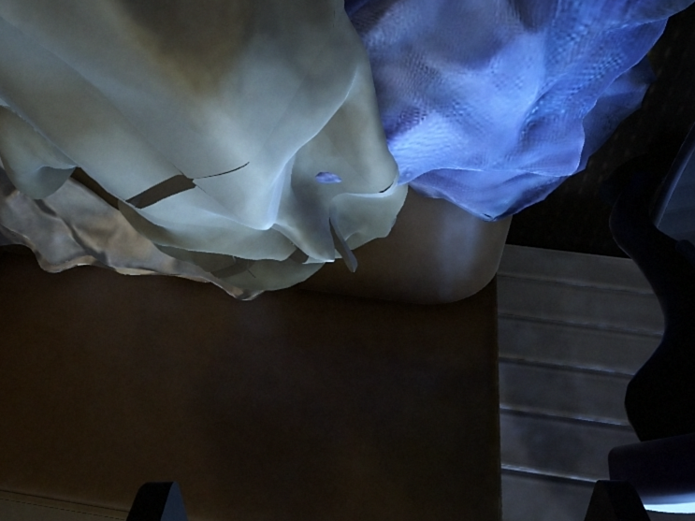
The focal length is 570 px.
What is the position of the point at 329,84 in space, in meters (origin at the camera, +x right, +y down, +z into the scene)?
(-0.008, -0.079, 0.255)

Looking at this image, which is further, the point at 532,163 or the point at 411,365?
the point at 411,365

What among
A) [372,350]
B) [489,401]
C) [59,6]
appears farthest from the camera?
[372,350]

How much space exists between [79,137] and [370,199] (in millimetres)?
194

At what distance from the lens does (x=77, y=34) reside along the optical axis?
0.195 metres

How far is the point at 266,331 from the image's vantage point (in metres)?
0.553

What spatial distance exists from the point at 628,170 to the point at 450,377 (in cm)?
23.2

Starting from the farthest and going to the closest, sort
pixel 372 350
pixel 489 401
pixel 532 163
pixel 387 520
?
pixel 372 350, pixel 489 401, pixel 387 520, pixel 532 163

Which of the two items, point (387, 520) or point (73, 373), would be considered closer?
point (387, 520)

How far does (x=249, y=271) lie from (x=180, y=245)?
0.267ft

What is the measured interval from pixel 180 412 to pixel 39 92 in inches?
12.31

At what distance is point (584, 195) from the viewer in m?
0.970

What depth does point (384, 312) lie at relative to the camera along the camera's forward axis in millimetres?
573

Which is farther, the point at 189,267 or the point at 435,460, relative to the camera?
the point at 189,267

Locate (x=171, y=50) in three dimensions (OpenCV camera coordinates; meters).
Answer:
(-0.056, -0.067, 0.184)

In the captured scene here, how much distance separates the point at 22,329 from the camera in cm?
55.2

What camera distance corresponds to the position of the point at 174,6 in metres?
0.198

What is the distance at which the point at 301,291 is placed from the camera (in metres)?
0.594

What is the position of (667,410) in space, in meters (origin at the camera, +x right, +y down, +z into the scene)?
(0.156, 0.073, 0.271)

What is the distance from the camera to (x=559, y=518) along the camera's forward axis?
55.6 cm

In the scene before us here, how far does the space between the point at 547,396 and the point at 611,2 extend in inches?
19.59

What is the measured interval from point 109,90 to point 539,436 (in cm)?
56.8

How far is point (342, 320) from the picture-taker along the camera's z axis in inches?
22.24
